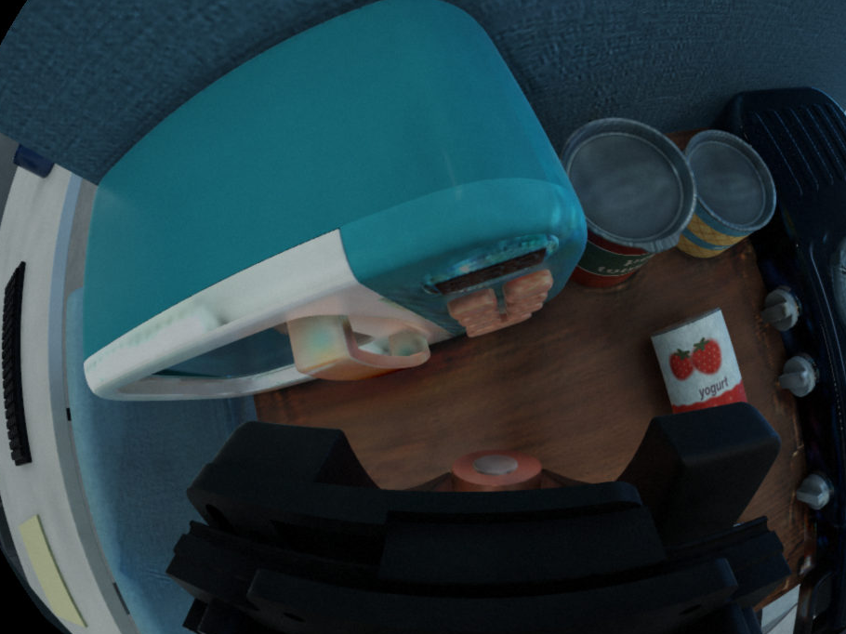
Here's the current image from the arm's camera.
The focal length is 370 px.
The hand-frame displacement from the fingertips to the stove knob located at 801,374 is 199 mm to the right, 22 mm up and 32 mm forward.
